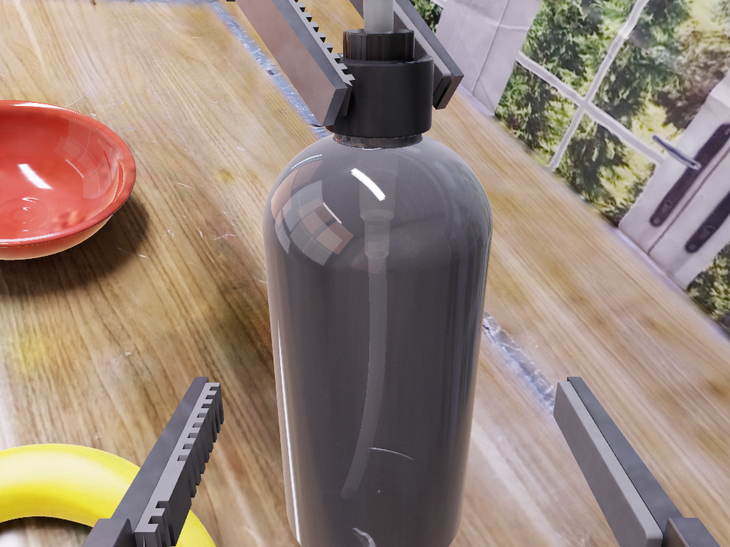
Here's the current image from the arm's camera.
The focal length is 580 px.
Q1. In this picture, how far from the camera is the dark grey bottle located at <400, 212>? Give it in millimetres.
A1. 146 mm

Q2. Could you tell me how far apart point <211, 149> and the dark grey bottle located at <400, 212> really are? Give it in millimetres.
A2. 474 mm

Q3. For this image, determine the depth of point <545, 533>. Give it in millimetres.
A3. 393 mm

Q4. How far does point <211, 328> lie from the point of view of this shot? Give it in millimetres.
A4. 432 mm

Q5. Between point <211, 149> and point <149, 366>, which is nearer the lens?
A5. point <149, 366>

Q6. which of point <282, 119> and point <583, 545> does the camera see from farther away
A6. point <282, 119>

